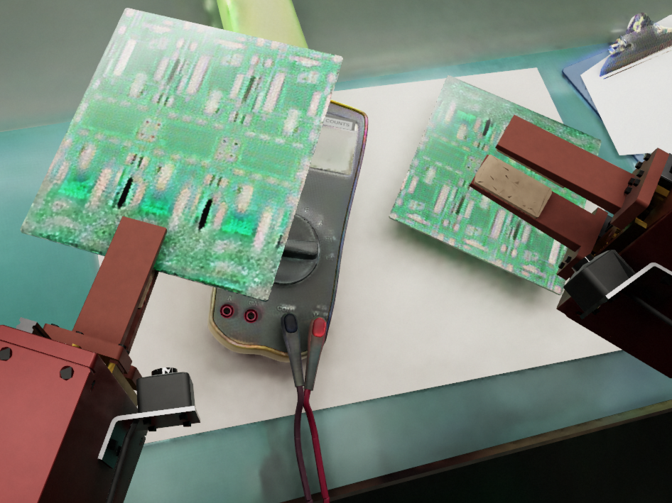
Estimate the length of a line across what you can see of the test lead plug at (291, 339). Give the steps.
Actual size ≈ 4.5 cm
Opposite edges: (288, 312), (298, 385)
Size in the image = √((298 - 288)² + (385 - 312)²) = 74 px
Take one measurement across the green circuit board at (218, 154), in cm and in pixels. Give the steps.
Actual size ≈ 13.1 cm
Opposite edges: (75, 114), (305, 179)
Size in the image = √((305 - 75)² + (179 - 114)²) = 239 px
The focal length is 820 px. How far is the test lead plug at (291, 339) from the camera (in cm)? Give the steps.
Distance from the camera = focal length · actual size / size in the image = 820 · 4.5 / 74 = 49.9 cm
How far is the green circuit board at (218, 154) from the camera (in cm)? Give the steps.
Distance from the camera = focal length · actual size / size in the image = 820 · 13.1 / 239 = 44.9 cm
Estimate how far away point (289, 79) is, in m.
0.45
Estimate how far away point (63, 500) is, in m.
0.32
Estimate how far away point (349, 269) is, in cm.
59.8
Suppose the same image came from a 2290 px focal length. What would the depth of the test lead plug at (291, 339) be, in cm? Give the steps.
Distance from the camera = focal length · actual size / size in the image = 2290 · 4.5 / 74 = 139.3 cm
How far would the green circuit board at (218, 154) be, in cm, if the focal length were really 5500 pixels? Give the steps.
Distance from the camera = focal length · actual size / size in the image = 5500 · 13.1 / 239 = 301.5 cm
